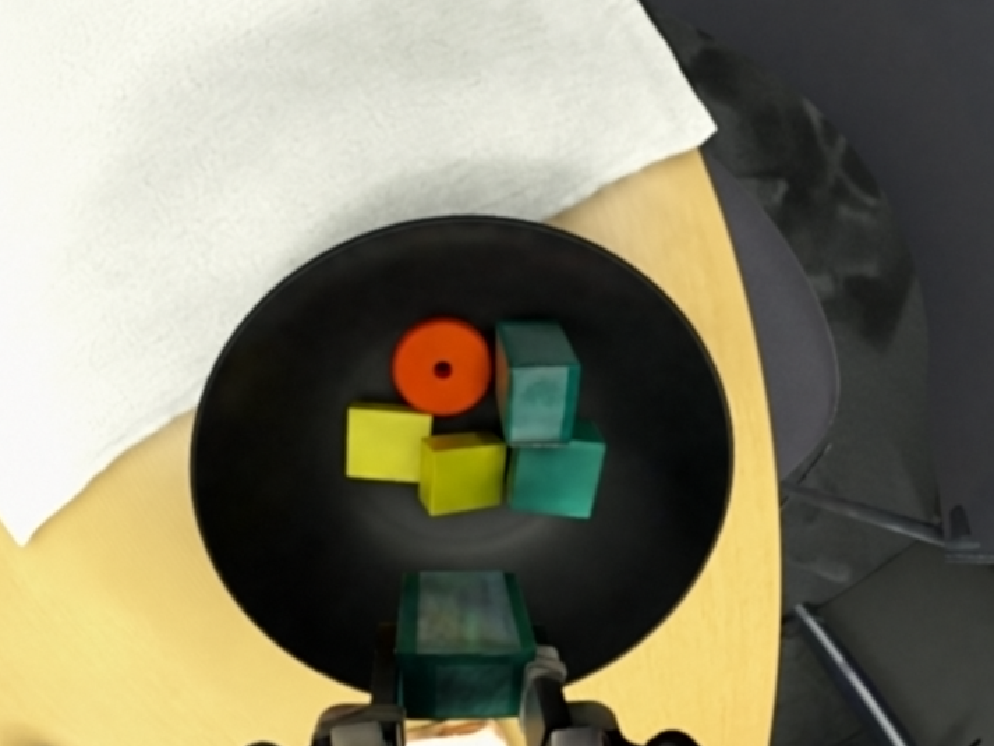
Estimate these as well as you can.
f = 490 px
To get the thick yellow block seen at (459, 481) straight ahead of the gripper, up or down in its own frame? up
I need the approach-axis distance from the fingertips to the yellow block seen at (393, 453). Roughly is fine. 3 in
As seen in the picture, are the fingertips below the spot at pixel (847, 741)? no
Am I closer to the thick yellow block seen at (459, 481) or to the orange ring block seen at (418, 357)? the thick yellow block
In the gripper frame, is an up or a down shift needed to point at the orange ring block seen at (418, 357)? up
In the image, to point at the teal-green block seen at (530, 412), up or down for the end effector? up
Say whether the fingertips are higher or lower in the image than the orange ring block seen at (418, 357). lower
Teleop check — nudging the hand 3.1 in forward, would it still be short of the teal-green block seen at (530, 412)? no
